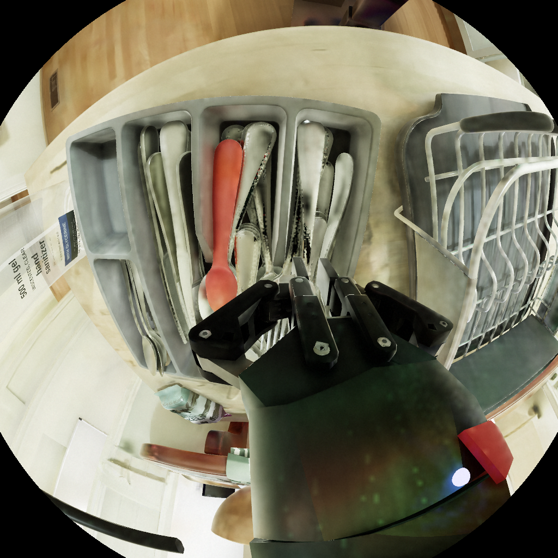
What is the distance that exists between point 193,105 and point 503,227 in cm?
34.1

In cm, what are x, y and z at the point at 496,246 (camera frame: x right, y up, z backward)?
(27.3, 4.1, -17.7)

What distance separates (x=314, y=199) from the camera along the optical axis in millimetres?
159

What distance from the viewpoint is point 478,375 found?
20.6cm

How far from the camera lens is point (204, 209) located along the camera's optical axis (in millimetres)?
150

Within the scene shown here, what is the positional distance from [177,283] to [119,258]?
0.215 ft

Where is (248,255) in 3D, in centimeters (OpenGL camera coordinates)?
(-2.5, 1.9, -18.3)

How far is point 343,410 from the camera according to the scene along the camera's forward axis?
0.038 meters

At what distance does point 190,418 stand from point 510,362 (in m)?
0.599

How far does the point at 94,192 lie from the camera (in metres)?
0.151

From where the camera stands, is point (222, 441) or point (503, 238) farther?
point (222, 441)

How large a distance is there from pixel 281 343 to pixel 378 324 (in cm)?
4.1

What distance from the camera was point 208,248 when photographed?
6.81 inches

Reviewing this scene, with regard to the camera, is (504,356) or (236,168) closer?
(236,168)

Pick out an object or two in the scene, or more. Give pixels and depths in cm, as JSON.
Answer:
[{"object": "red-orange spoon", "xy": [230, 159], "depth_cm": 14.5}, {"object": "fork", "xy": [308, 129], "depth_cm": 13.6}, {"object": "knife", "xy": [164, 202], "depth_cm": 16.1}]

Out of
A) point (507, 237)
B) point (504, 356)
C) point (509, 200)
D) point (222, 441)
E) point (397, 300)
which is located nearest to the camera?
point (397, 300)

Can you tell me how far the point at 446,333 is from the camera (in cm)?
8.4

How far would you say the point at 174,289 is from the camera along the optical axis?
218 millimetres
